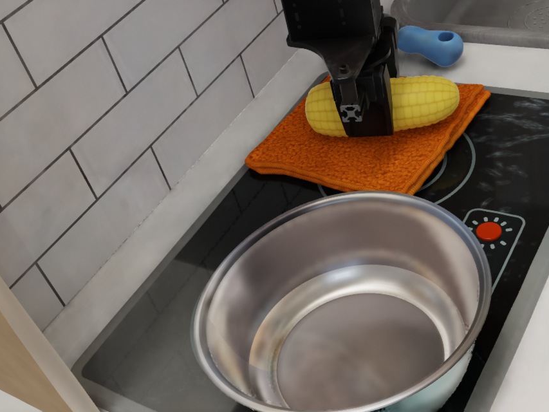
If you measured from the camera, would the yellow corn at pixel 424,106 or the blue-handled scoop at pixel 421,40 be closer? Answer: the yellow corn
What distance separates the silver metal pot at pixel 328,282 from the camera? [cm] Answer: around 36.8 cm
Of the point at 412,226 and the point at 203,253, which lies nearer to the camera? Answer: the point at 412,226
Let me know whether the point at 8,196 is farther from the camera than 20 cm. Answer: yes
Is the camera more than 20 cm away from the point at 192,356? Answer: yes
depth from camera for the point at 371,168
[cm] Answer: around 42.1 cm
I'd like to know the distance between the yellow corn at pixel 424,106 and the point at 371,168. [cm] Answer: around 4.4 cm
